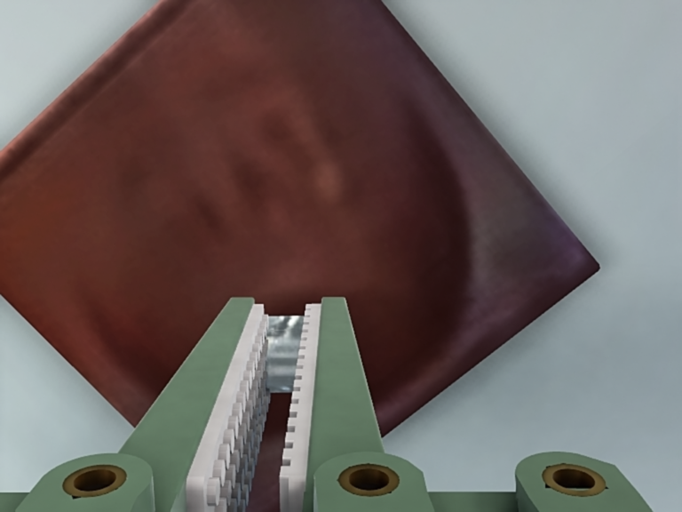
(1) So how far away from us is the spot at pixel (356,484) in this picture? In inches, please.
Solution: 2.9
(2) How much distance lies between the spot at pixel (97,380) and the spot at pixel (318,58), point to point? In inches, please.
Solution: 3.4
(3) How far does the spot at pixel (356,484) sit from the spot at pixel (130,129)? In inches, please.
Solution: 4.0
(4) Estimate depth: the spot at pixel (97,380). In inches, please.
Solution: 6.5
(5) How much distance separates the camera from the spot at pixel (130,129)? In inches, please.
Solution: 6.0
